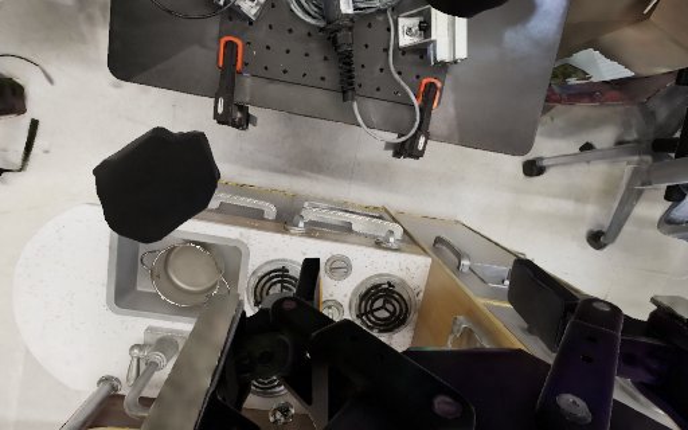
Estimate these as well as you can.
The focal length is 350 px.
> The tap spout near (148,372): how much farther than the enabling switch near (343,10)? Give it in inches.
7.0 inches
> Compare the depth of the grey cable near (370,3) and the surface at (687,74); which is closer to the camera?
the grey cable near (370,3)
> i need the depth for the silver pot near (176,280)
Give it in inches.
29.0 inches
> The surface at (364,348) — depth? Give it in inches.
3.3 inches
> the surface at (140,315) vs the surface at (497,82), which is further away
the surface at (140,315)
